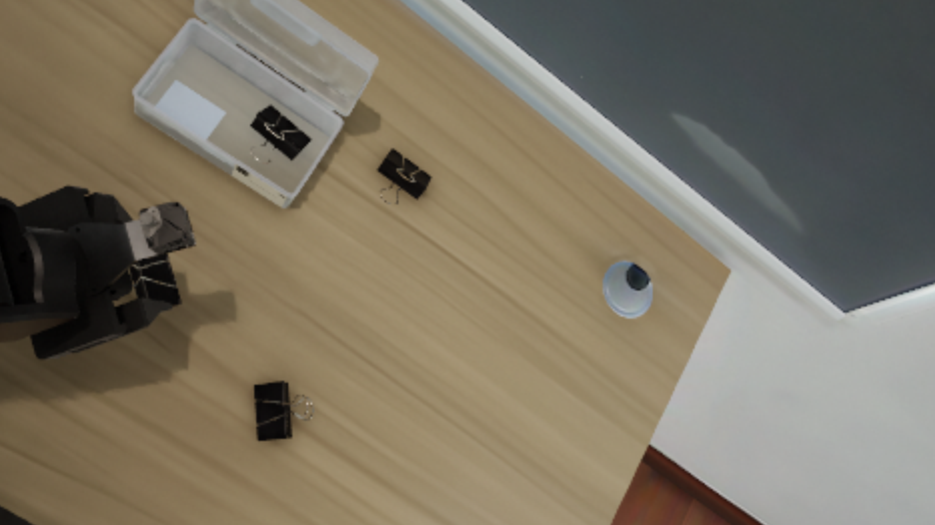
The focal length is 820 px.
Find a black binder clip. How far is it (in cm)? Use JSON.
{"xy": [269, 401], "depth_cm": 72.4}
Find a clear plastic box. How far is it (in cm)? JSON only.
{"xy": [225, 87], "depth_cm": 77.8}
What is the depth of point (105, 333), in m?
0.530
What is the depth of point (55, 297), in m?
0.494
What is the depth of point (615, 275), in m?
0.907
